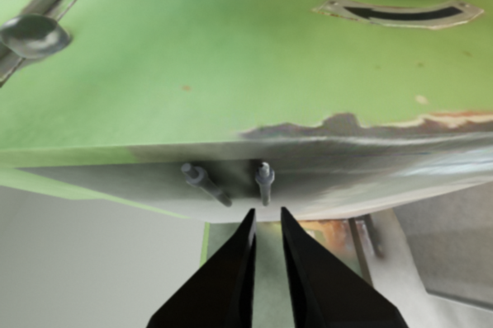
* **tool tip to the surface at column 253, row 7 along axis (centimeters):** 3
